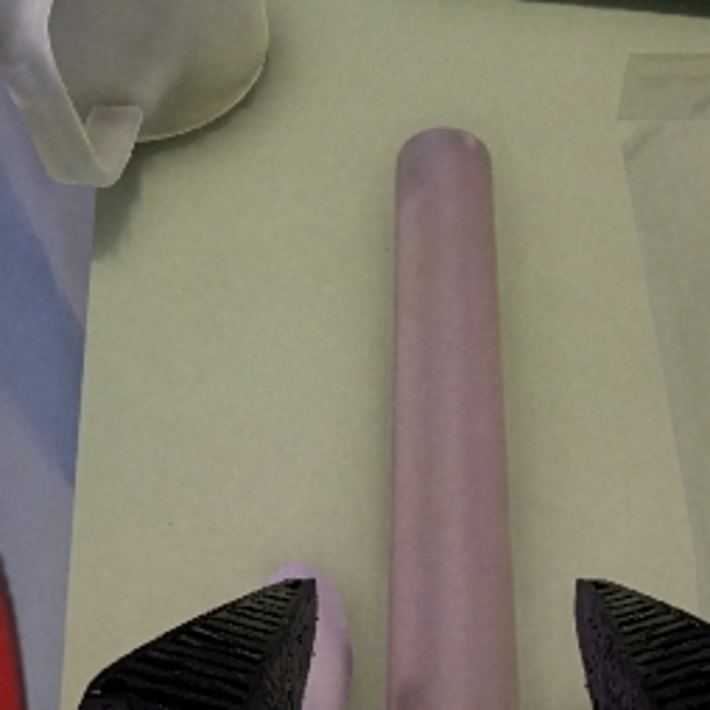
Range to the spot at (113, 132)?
12.1 inches
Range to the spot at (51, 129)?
10.5 inches
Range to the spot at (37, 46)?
9.6 inches
